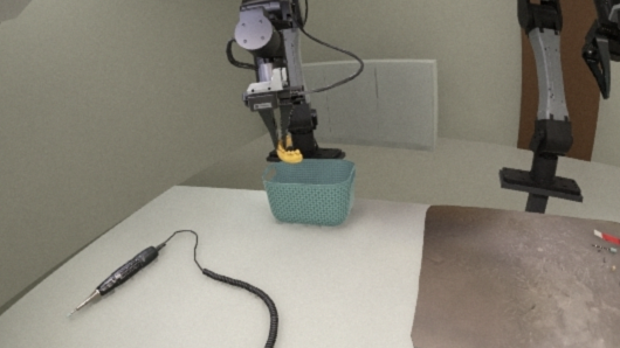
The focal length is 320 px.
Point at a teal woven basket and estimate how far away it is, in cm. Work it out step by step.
Position in the image: (329, 197)
Edges: (267, 192), (354, 192)
Size in pixels = 354 - 267 = 87 px
Actual size ~ 15.3 cm
Depth = focal length * actual size / size in pixels = 320 * 15.3 / 87 = 56.3 cm
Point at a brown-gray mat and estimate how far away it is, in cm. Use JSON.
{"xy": [527, 298], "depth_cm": 31.6}
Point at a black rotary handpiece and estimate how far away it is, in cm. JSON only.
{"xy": [130, 268], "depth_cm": 51.5}
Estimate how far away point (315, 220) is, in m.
0.549
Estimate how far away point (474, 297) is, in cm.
34.8
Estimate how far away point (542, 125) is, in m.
0.453
